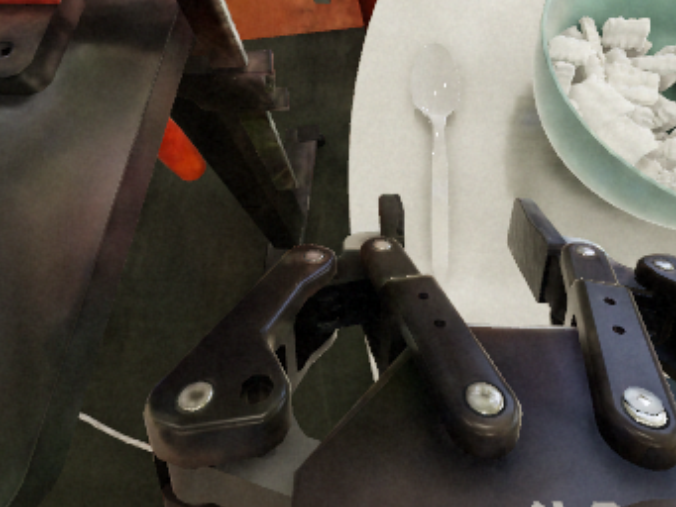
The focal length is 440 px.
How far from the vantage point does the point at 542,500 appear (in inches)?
2.65

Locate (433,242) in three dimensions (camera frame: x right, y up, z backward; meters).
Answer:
(0.051, 0.008, -0.229)

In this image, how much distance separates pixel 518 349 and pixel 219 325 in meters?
0.061

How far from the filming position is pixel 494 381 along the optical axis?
0.076m

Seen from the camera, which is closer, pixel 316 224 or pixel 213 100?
pixel 213 100

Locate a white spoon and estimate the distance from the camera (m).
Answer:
(433, 64), 0.253 m

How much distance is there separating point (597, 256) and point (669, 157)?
5.91 inches

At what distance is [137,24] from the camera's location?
18.4cm

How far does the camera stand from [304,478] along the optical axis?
0.244 ft

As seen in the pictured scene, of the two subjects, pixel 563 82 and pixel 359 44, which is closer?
pixel 563 82

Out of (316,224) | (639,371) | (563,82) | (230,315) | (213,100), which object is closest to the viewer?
(639,371)

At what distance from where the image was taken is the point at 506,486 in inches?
2.73

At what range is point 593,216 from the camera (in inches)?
9.05

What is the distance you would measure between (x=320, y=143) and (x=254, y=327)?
3.272ft

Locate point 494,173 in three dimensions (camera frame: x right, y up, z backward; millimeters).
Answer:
(91, 47, -240)

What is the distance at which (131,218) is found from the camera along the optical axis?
0.582 ft

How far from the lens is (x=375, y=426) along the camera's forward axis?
0.079 metres

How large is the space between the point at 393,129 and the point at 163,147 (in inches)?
6.21
